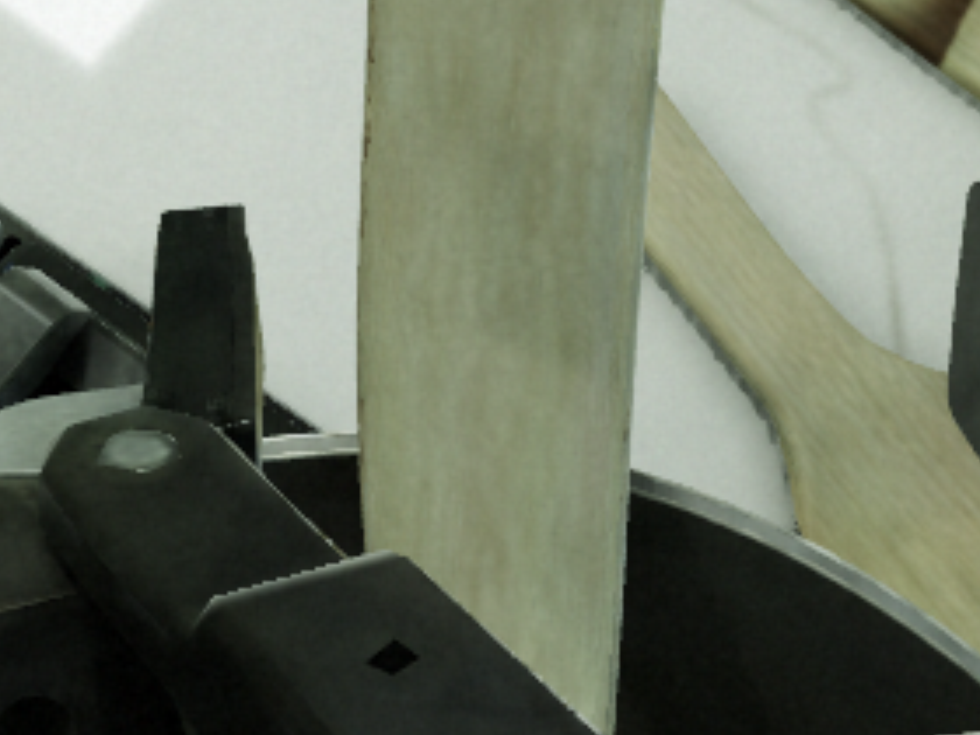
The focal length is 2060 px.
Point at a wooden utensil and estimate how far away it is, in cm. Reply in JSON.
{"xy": [481, 64], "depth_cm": 19.6}
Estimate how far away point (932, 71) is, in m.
0.422
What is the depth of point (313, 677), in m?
0.093
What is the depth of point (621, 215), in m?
0.199
